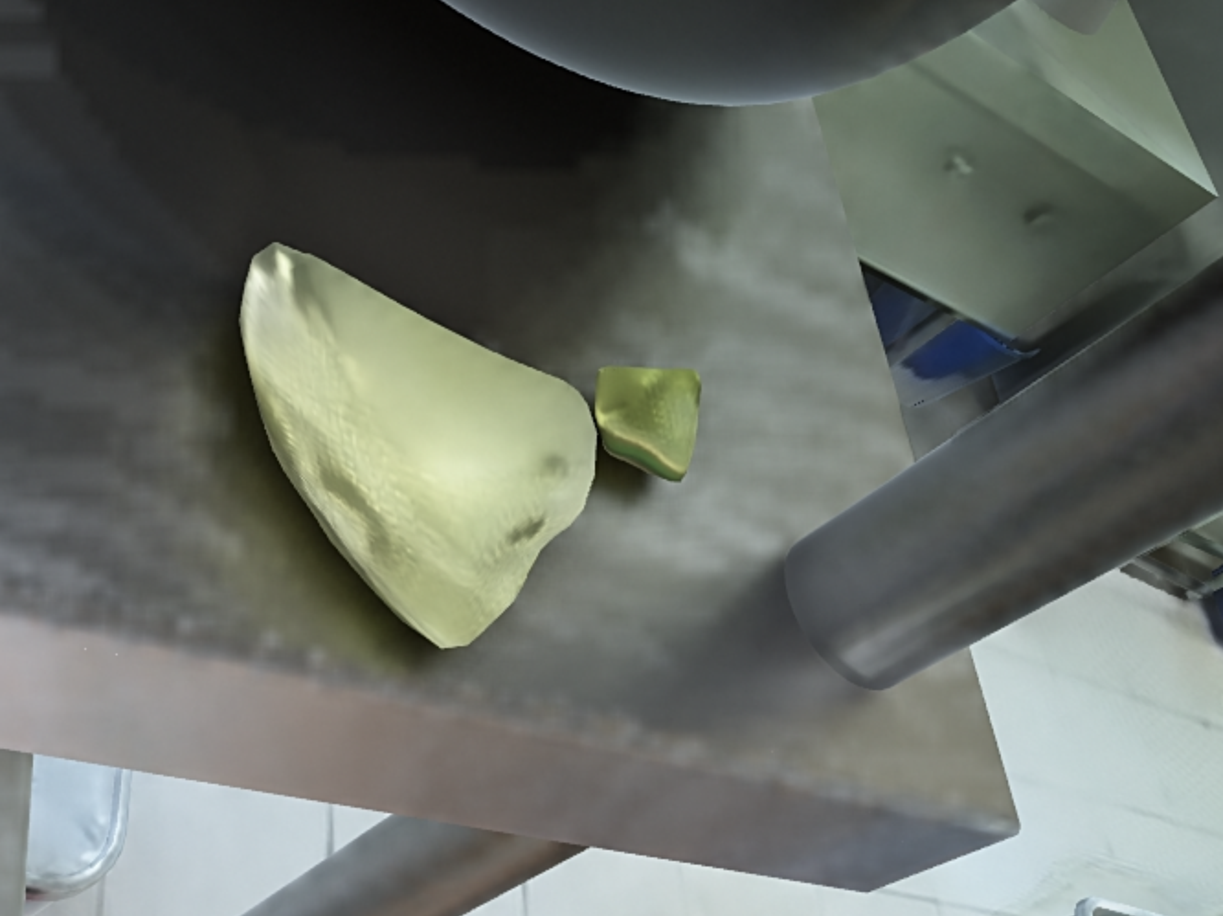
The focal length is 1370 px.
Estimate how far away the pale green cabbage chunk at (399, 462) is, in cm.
15.2
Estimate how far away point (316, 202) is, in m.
0.175
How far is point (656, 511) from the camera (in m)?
0.186
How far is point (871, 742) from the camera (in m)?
0.191
